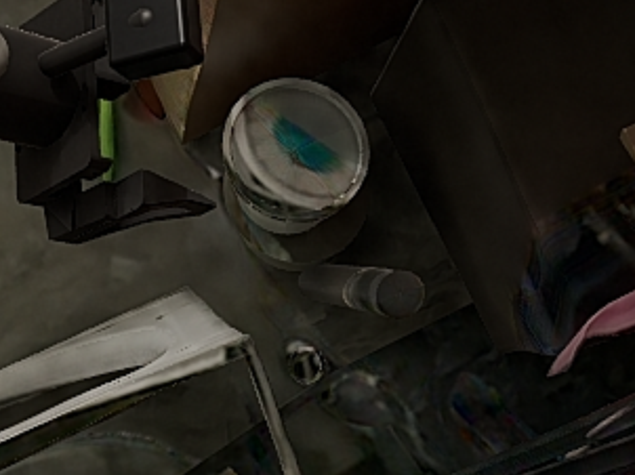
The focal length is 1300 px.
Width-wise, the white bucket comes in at 13 centimeters.
